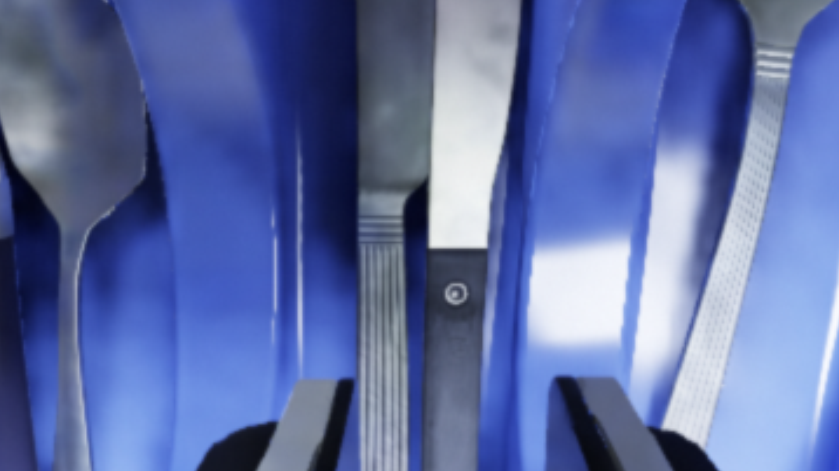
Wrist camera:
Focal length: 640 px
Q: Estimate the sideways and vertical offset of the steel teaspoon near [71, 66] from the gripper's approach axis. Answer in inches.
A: 2.6 in left, then 1.8 in up
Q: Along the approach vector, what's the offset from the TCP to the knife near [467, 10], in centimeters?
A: 4.9 cm
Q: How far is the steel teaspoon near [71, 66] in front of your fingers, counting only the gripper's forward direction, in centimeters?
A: 5.2 cm
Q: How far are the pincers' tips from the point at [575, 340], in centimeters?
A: 5.8 cm
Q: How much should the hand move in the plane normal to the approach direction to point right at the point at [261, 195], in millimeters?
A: 34 mm left, then 21 mm up
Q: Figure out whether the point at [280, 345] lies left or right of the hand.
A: Left
